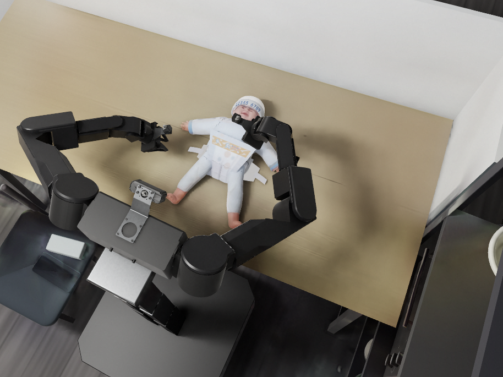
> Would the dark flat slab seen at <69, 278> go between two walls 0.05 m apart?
No
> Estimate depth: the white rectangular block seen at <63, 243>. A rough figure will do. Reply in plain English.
Depth: 2.2 m.
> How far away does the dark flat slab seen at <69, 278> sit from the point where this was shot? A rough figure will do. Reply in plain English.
Roughly 2.2 m.
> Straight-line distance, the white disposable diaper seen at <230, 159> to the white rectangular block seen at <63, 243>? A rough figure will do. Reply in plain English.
approx 0.8 m
